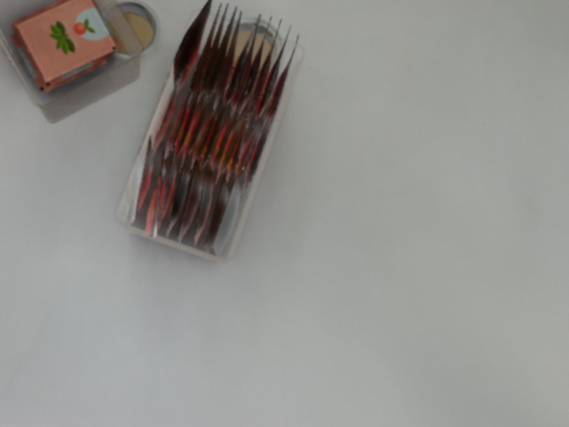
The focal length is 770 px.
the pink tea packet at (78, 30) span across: 7.4 cm.
